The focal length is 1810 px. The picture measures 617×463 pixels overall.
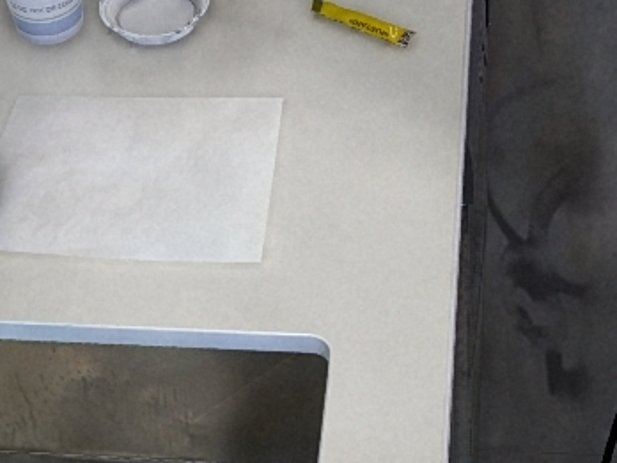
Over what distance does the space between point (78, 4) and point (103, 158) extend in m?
0.17

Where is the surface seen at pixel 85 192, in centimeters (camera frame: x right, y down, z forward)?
(-17.4, -3.0, 141.0)

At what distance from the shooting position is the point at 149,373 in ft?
4.46

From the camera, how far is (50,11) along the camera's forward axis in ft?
4.94

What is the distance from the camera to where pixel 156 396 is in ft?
4.52

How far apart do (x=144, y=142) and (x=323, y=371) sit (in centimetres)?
24.9

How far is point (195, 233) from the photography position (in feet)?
4.50

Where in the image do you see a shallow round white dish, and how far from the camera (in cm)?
(164, 11), 155.1 cm

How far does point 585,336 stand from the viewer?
2.40 meters

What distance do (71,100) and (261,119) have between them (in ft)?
0.53

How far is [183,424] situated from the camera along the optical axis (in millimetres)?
1401

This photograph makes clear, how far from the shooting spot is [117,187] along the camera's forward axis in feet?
4.63

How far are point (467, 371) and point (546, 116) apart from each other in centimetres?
102.5

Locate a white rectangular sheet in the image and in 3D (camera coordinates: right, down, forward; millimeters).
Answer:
[199,149], at (-86, -65, 1434)

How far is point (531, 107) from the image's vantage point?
2.70 metres

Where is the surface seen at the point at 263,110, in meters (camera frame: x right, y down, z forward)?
(-0.036, -0.097, 1.461)
